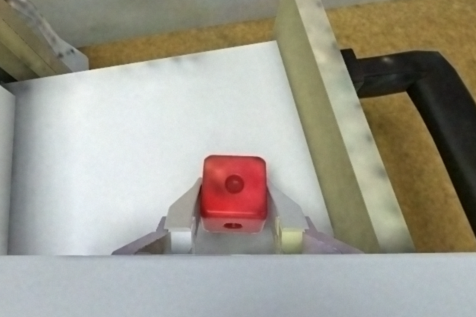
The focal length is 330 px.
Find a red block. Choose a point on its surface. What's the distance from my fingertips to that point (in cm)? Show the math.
Where the fingertips would meet: at (233, 190), depth ≈ 19.9 cm
Red block: at (238, 193), depth ≈ 17.4 cm
Ahead = object depth - fingertip depth = 17.4 - 19.9 = -2.5 cm
Right of the fingertips ≈ 0.2 cm
Down from the fingertips ≈ -0.5 cm
Total distance = √(ahead² + right² + down²) = √((-2.5)² + 0.2² + (-0.5)²) = 2.6 cm
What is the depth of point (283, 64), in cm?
26.7
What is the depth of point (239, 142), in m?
0.243
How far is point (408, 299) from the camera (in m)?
0.078
